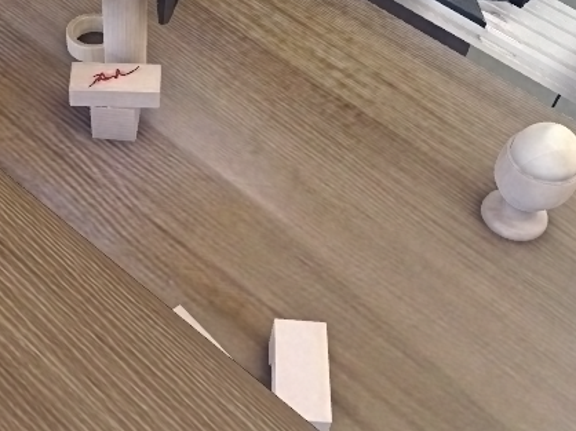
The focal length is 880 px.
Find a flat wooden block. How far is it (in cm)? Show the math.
Location: (88, 79)
Edge pixels: (70, 83), (159, 86)
Span in the image = √((159 − 70)² + (86 − 83)²) = 89 px
Real span ≈ 6.0 cm
Distance = focal length × real span ÷ span in the image = 880 × 6.0 ÷ 89 = 59.3 cm
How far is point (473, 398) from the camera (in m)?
0.50
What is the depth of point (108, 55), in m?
0.62
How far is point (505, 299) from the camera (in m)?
0.54
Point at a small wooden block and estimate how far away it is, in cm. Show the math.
Location: (123, 128)
Edge pixels: (90, 122), (137, 124)
Span in the image = √((137 − 90)² + (124 − 122)²) = 47 px
Real span ≈ 3.2 cm
Distance = focal length × real span ÷ span in the image = 880 × 3.2 ÷ 47 = 59.9 cm
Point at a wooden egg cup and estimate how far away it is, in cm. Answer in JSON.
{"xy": [511, 218], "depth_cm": 57.1}
